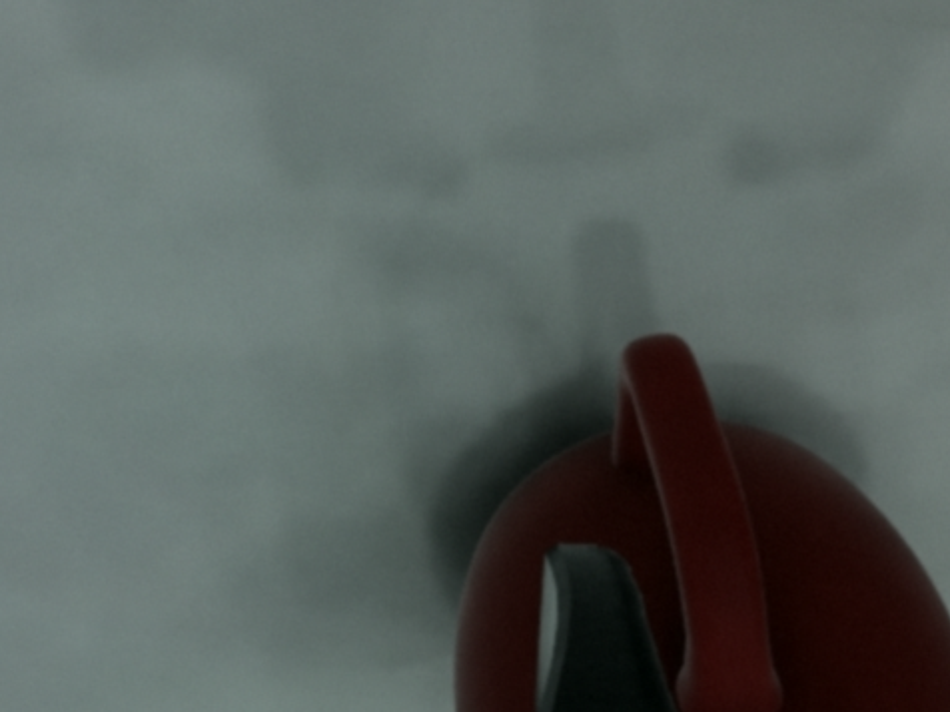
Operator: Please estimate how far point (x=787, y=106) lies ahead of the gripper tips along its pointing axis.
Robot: 9.4 cm
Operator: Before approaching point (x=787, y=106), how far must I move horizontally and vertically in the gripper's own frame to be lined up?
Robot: 2.1 cm right / 3.2 cm up
